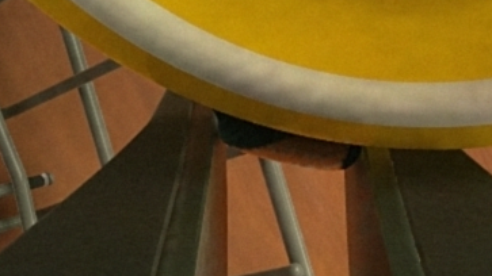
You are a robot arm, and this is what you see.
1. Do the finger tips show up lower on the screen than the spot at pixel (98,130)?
no
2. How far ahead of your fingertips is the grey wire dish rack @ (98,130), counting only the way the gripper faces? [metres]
0.062 m
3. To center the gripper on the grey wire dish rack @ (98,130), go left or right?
left
